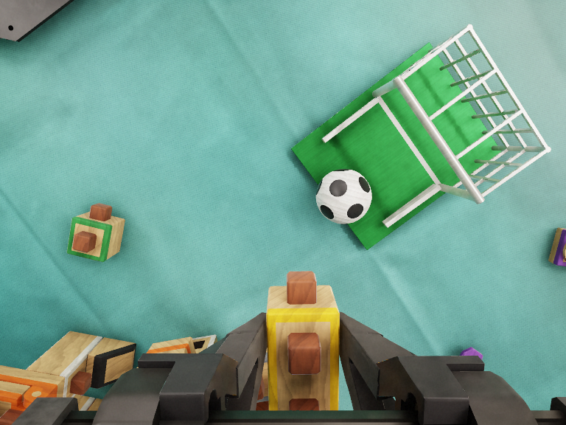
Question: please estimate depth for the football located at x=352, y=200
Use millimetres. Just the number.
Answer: 293

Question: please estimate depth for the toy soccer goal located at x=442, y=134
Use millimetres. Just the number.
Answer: 329

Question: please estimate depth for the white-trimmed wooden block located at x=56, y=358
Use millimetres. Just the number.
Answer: 326

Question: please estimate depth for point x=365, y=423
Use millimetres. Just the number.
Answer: 103

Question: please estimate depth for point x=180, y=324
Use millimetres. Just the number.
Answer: 367

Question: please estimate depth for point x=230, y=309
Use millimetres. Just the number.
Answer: 364

